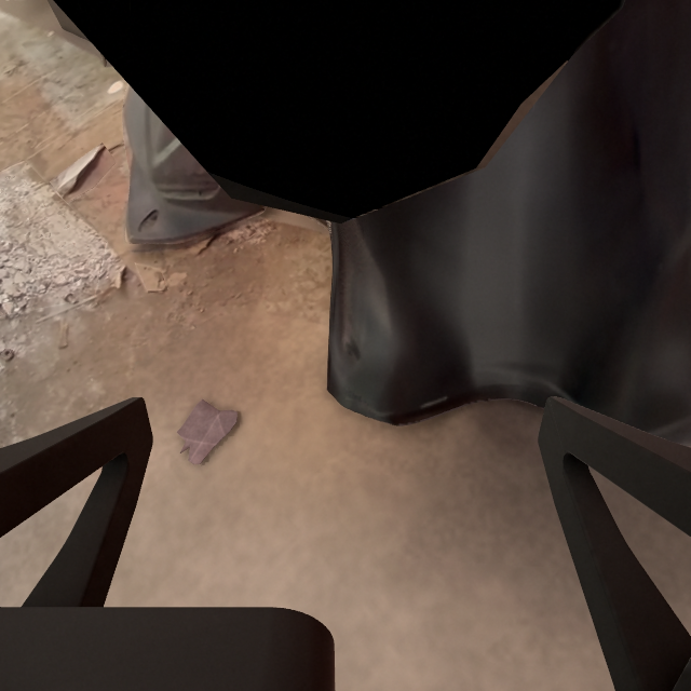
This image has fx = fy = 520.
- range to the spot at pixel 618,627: 9.7 cm
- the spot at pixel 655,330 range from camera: 42.4 cm
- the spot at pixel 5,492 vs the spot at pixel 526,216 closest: The spot at pixel 5,492
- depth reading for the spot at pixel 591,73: 48.4 cm
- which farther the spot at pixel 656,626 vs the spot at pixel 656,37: The spot at pixel 656,37
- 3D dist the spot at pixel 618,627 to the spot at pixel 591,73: 52.6 cm
